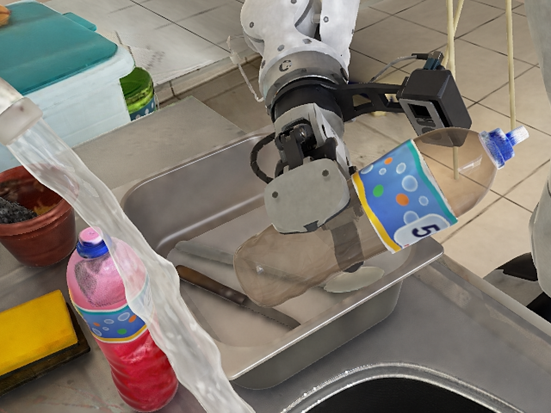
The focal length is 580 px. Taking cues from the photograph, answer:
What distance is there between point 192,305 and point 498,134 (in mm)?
433

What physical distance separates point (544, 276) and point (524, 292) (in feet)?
1.714

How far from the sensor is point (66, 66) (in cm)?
123.1

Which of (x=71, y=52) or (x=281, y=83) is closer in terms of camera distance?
(x=281, y=83)

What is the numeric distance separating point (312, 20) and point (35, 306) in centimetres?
43.4

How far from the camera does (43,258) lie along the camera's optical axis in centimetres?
74.3

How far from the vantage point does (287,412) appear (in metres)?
0.587

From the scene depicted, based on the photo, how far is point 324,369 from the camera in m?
0.615

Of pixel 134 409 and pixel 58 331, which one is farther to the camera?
pixel 58 331

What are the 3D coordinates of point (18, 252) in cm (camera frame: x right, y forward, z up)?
(-31.6, 72.9, -5.7)

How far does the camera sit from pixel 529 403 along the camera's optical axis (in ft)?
1.844

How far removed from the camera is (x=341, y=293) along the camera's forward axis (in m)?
0.689

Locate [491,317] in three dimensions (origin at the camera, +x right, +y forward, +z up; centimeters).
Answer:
(23.8, 63.5, -12.3)

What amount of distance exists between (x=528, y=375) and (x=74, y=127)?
1034mm

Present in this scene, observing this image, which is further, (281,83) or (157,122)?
(157,122)

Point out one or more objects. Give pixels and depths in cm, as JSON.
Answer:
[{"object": "knife", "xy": [239, 298], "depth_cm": 68.4}, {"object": "yellow sponge", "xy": [11, 332], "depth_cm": 63.7}, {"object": "clear soap bottle", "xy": [422, 191], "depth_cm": 37.2}, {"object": "dark brown sponge", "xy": [3, 387], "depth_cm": 62.0}]

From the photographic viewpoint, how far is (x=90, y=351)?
661 mm

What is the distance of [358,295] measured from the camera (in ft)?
1.838
